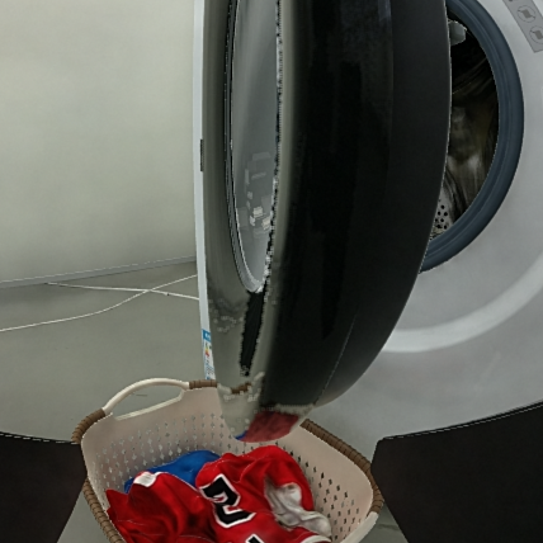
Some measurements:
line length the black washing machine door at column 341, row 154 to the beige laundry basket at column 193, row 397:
0.448 m
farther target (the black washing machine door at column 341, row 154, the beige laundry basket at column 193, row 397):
The beige laundry basket
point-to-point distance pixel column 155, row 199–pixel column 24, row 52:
0.686 m
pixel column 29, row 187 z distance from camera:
0.941 m
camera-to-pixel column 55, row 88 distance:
0.908 m
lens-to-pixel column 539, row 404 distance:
0.041 m
